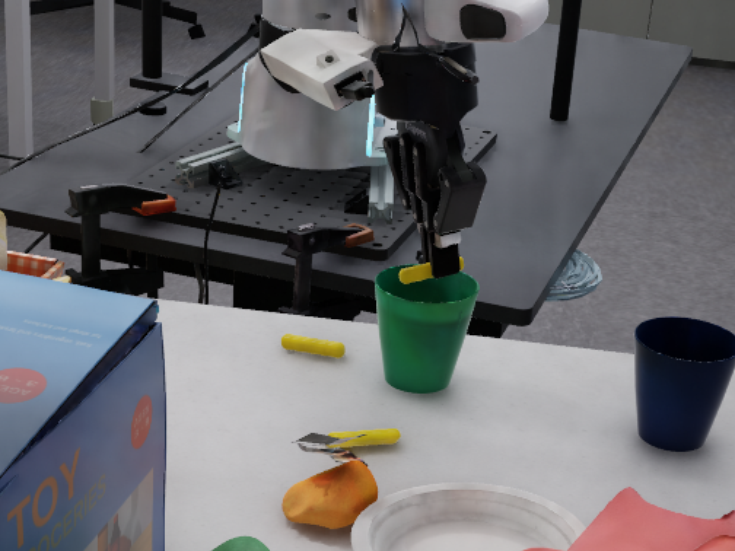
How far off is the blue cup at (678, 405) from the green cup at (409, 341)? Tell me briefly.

Roughly 8.2 inches.

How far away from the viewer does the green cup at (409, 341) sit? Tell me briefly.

The green cup at (409, 341) sits about 45.4 inches away.

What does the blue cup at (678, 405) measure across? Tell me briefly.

It measures about 2.7 inches.

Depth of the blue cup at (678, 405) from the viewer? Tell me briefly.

Estimated at 43.8 inches.

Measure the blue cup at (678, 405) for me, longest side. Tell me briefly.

Looks like 4.0 inches.

